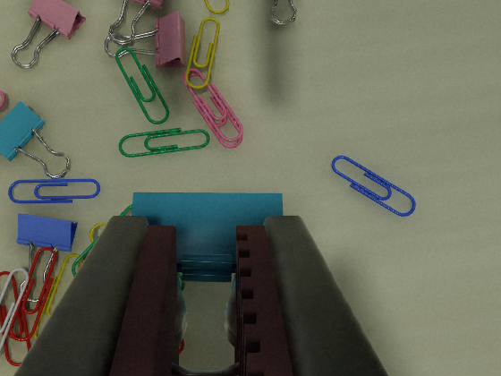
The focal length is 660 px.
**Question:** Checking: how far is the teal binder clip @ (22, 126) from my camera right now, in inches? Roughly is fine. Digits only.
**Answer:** 9

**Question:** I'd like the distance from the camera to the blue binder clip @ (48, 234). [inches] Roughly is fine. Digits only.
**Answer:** 9

